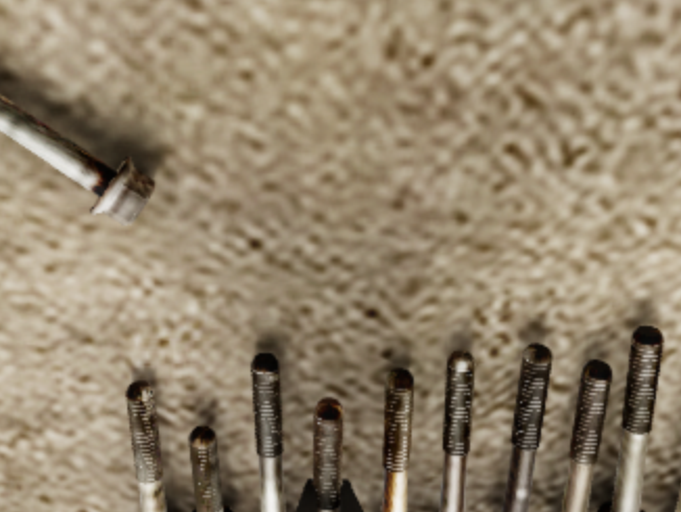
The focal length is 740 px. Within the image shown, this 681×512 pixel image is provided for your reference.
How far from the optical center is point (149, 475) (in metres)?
0.141

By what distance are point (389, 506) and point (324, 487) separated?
2.2cm

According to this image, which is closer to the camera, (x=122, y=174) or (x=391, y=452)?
(x=122, y=174)

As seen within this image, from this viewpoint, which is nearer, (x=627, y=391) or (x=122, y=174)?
(x=122, y=174)

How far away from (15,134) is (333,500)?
0.264 ft

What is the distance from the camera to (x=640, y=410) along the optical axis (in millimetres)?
139

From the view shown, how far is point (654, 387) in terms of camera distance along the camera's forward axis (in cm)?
13.7

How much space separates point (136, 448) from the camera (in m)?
0.139

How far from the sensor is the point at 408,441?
0.141 metres

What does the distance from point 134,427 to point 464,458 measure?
0.205 feet

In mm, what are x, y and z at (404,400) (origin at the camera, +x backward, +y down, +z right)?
(-136, 26, 11)

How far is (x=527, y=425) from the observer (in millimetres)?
139

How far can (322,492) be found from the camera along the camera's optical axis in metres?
0.131

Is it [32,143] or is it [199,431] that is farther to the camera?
[199,431]

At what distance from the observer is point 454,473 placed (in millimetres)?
144

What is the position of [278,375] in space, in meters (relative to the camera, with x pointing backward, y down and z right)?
(-0.135, 0.022, -0.011)

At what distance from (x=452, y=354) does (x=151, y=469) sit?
0.201ft

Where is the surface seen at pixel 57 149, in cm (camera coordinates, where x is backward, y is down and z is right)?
(-10.9, -1.6, -4.3)

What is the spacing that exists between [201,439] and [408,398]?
0.128ft

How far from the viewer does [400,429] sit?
0.455 ft
